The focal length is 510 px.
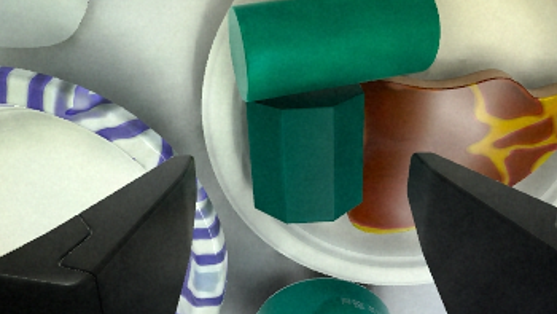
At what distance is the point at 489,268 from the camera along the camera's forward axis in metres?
0.079

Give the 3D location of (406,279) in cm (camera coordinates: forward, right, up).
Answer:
(21.6, 5.3, -5.1)

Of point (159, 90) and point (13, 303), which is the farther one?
point (159, 90)

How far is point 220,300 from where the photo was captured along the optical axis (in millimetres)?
192

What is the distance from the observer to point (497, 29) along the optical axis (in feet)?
0.599

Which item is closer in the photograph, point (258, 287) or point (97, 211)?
point (97, 211)

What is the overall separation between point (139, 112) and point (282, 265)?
94 millimetres

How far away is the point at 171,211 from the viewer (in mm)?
87

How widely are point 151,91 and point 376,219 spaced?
100mm

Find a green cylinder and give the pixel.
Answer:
(363, 18)

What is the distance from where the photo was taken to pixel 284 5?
0.147m

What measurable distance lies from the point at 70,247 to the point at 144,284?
1.4 cm

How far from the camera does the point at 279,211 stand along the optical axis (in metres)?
0.171

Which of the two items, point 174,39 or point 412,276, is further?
point 412,276

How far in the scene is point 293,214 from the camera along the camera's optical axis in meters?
0.169

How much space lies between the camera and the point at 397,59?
0.154 m

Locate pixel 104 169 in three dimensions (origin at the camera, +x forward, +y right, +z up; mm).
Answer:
(205, -70, -5)

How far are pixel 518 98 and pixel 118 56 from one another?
143 millimetres
